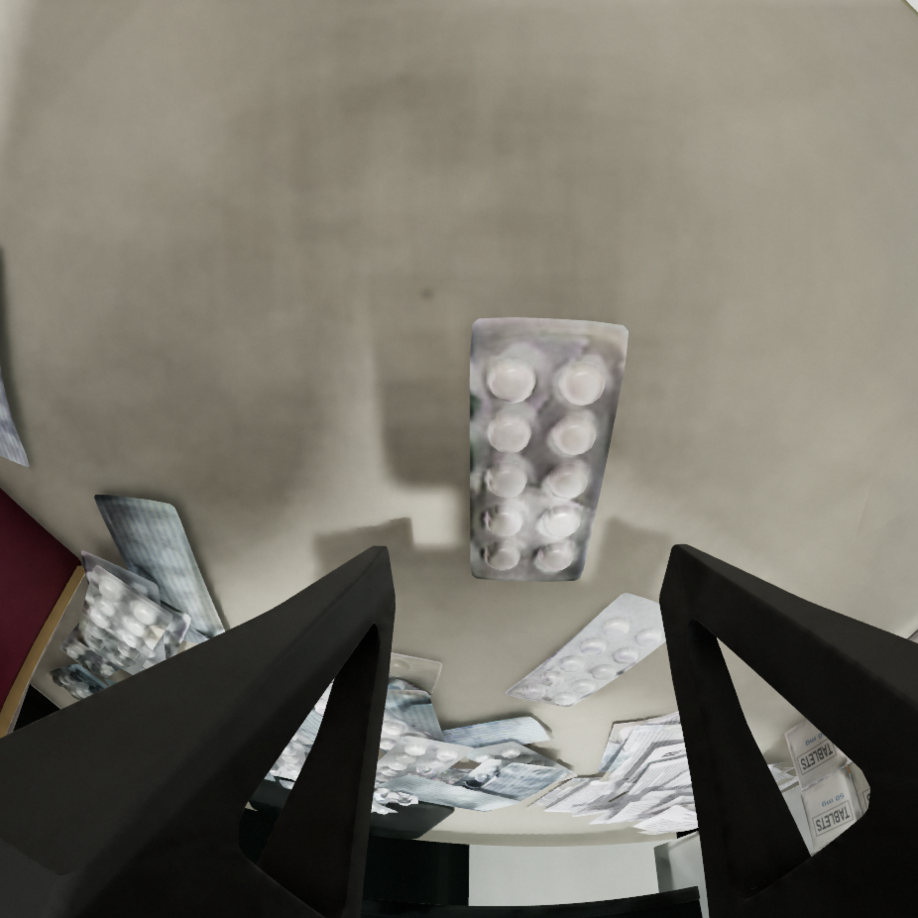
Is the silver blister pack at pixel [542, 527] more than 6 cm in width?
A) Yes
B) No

B)

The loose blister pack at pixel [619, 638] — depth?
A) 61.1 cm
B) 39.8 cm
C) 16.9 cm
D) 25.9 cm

C)

